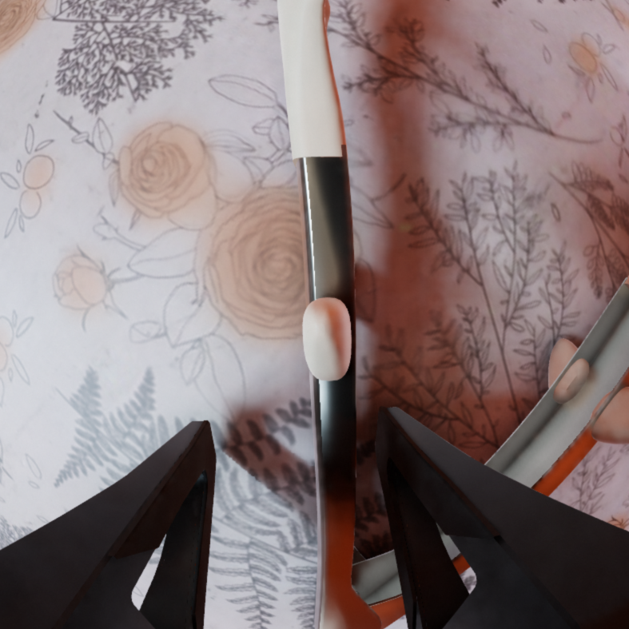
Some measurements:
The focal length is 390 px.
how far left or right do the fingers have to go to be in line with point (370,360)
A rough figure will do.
right: 2 centimeters
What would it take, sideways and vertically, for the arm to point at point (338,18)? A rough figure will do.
right: 1 centimeter and up: 11 centimeters
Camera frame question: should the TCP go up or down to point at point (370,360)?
up
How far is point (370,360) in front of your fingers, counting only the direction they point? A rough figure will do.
approx. 1 centimeter
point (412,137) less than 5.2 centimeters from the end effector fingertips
no
